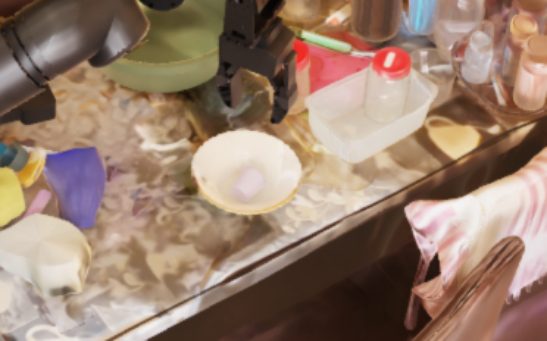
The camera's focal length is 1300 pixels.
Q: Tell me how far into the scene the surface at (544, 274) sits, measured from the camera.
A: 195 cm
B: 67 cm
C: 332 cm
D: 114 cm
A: A
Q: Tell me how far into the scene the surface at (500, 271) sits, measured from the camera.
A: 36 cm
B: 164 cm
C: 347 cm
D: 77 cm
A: B
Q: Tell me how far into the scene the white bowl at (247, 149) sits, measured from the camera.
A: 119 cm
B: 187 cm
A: B
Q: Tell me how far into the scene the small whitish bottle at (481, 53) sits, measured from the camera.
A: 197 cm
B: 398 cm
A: A
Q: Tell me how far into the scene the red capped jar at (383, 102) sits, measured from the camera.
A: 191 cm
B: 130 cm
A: A
